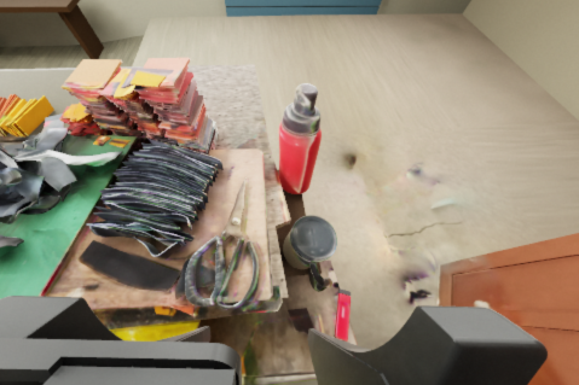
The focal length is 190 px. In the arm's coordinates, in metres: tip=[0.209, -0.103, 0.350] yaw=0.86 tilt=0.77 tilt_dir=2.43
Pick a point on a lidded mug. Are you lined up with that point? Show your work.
Lidded mug: pixel (312, 232)
Spot straight below the gripper: (263, 313)
Offset right in the picture ≈ 0.094 m
Offset up in the picture ≈ 0.150 m
Picture right, in the arm's axes = (cos(yaw), sin(yaw)) = (cos(0.86), sin(0.86)) = (0.652, 0.758)
Picture up, in the arm's axes = (-sin(yaw), cos(yaw)) = (-0.758, 0.652)
Move = offset right × picture right + offset up × picture up = 0.094 × (0.652, 0.758) + 0.150 × (-0.758, 0.652) = (-0.052, 0.169) m
New position = tip + move = (0.209, -0.103) + (-0.052, 0.169) = (0.157, 0.066) m
Distance to move = √((-0.052)² + 0.169²) = 0.177 m
Lined up (within 0.02 m)? 0.177 ≥ 0.02, so no
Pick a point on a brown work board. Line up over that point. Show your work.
Brown work board: pixel (97, 297)
Spot straight below the gripper: (263, 313)
Offset right in the picture ≈ -0.249 m
Offset up in the picture ≈ 0.023 m
Picture right, in the arm's axes = (cos(yaw), sin(yaw)) = (cos(0.86), sin(0.86)) = (0.652, 0.758)
Picture up, in the arm's axes = (-sin(yaw), cos(yaw)) = (-0.758, 0.652)
Move = offset right × picture right + offset up × picture up = -0.249 × (0.652, 0.758) + 0.023 × (-0.758, 0.652) = (-0.180, -0.174) m
New position = tip + move = (0.209, -0.103) + (-0.180, -0.174) = (0.029, -0.277) m
Distance to move = √((-0.180)² + (-0.174)²) = 0.250 m
Lined up before moving (within 0.02 m)? 0.250 ≥ 0.02, so no
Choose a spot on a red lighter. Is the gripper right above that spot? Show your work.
Red lighter: pixel (343, 293)
Spot straight below the gripper: (263, 313)
Offset right in the picture ≈ 0.181 m
Offset up in the picture ≈ 0.042 m
Picture right, in the arm's axes = (cos(yaw), sin(yaw)) = (cos(0.86), sin(0.86)) = (0.652, 0.758)
Picture up, in the arm's axes = (-sin(yaw), cos(yaw)) = (-0.758, 0.652)
Move = offset right × picture right + offset up × picture up = 0.181 × (0.652, 0.758) + 0.042 × (-0.758, 0.652) = (0.086, 0.165) m
New position = tip + move = (0.209, -0.103) + (0.086, 0.165) = (0.295, 0.062) m
Distance to move = √(0.086² + 0.165²) = 0.186 m
Lined up (within 0.02 m)? 0.186 ≥ 0.02, so no
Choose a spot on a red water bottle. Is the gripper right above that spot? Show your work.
Red water bottle: pixel (304, 153)
Spot straight below the gripper: (263, 313)
Offset right in the picture ≈ 0.075 m
Offset up in the picture ≈ 0.299 m
Picture right, in the arm's axes = (cos(yaw), sin(yaw)) = (cos(0.86), sin(0.86)) = (0.652, 0.758)
Picture up, in the arm's axes = (-sin(yaw), cos(yaw)) = (-0.758, 0.652)
Move = offset right × picture right + offset up × picture up = 0.075 × (0.652, 0.758) + 0.299 × (-0.758, 0.652) = (-0.178, 0.252) m
New position = tip + move = (0.209, -0.103) + (-0.178, 0.252) = (0.031, 0.149) m
Distance to move = √((-0.178)² + 0.252²) = 0.309 m
Lined up (within 0.02 m)? 0.309 ≥ 0.02, so no
